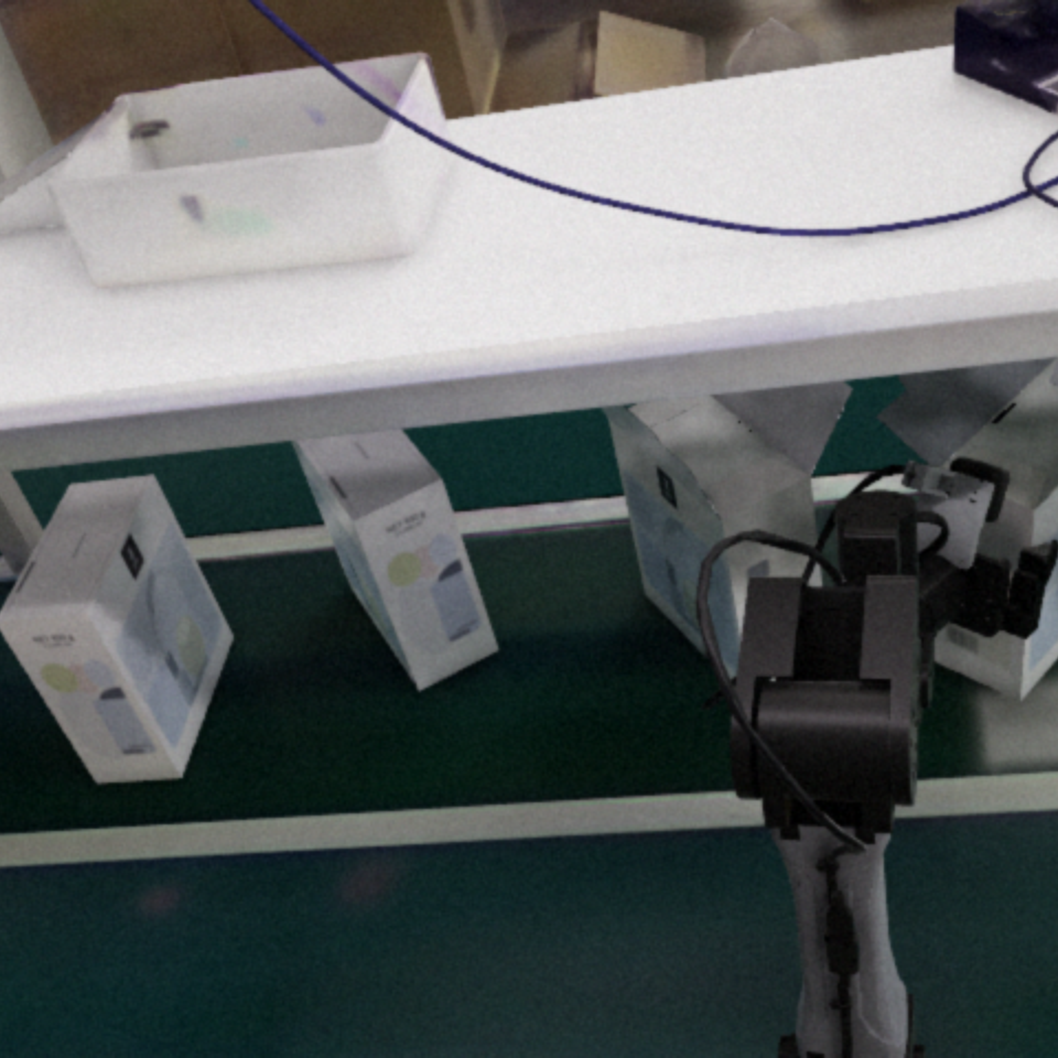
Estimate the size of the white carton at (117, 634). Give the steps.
Physical size ≈ 26.9 cm
Endpoints: (55, 510), (185, 770)
Size in the image = √((185 − 55)² + (770 − 510)²) = 291 px
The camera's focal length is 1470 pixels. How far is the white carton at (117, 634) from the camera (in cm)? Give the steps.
Distance = focal length × physical size ÷ size in the image = 1470 × 26.9 ÷ 291 = 135.9 cm
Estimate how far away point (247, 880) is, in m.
1.260
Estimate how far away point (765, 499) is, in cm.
118.6
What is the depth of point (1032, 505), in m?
1.119
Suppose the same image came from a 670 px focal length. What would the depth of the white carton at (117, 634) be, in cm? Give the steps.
Distance = focal length × physical size ÷ size in the image = 670 × 26.9 ÷ 291 = 61.9 cm
